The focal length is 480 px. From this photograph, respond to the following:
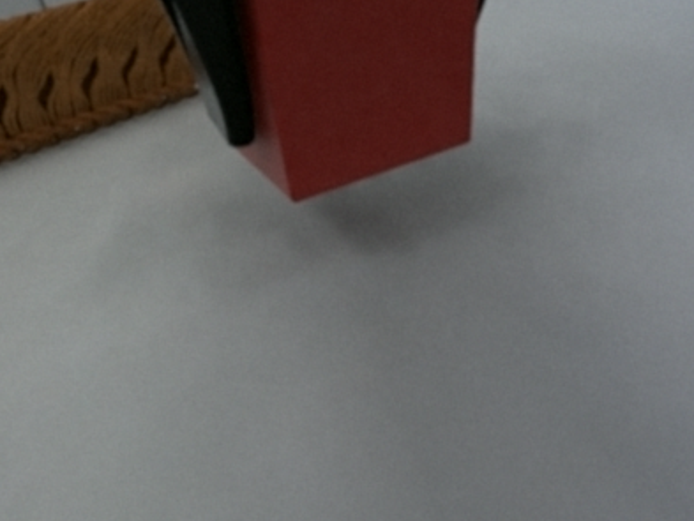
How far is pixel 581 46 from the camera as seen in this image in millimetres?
269

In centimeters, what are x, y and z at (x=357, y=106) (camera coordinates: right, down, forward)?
(0.1, -3.0, 10.2)

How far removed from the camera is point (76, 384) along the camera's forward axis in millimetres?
96

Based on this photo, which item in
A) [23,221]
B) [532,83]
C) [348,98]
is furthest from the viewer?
[532,83]

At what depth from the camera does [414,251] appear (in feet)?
0.41

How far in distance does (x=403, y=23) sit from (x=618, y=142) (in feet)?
0.32

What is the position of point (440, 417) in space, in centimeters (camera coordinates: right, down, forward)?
(1.5, 2.7, 8.0)

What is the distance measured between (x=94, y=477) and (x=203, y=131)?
20.5 centimetres

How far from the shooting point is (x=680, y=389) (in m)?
0.08

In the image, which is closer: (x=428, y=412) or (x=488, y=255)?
(x=428, y=412)

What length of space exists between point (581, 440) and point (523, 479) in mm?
12

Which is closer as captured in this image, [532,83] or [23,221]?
[23,221]

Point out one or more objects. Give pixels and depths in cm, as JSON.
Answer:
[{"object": "brown wicker basket", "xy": [78, 60], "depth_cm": 25.4}]

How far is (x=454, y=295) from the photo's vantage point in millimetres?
108

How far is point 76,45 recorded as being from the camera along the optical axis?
0.25 metres

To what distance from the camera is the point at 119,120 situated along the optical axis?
0.955 ft

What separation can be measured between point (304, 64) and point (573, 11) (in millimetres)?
317

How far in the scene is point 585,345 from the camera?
92 millimetres
